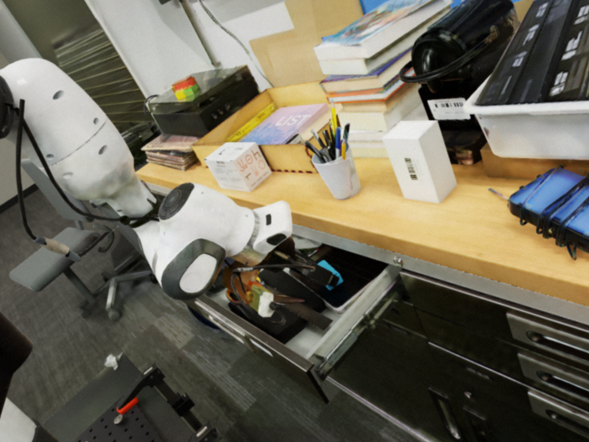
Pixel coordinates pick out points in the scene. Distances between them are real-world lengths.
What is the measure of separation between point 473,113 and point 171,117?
4.096 feet

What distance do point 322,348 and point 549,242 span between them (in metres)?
0.369

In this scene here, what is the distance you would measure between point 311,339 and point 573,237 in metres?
0.468

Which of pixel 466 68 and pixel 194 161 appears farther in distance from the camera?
pixel 194 161

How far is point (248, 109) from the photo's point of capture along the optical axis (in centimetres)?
148.8

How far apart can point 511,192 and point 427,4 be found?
41.7cm

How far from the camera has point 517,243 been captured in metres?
0.625

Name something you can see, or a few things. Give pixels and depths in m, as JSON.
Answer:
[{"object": "white box", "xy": [431, 164], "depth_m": 0.734}]

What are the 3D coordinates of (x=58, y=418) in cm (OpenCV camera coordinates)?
(-50.0, 41.7, 97.5)

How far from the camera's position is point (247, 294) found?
0.761m

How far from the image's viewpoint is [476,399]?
0.908m

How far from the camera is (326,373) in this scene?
76.4 centimetres

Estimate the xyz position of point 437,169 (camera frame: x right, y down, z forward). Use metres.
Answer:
(0.229, -0.083, 0.746)

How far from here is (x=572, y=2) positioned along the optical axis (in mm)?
695

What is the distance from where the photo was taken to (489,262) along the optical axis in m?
0.624

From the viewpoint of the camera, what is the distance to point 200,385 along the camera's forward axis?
6.809 feet

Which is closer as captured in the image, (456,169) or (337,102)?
(456,169)

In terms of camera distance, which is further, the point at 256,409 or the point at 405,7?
the point at 256,409
